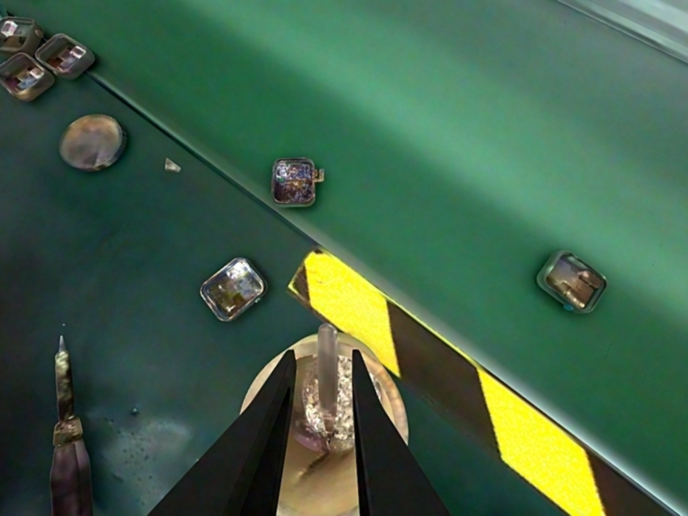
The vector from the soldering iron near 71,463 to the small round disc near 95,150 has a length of 241 mm.
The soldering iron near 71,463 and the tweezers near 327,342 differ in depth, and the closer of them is the tweezers.
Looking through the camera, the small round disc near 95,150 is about 217 mm away.
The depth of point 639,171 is 221 mm.
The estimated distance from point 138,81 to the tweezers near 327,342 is 317 mm.
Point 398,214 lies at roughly 213 mm from the camera.
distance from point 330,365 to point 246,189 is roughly 167 mm
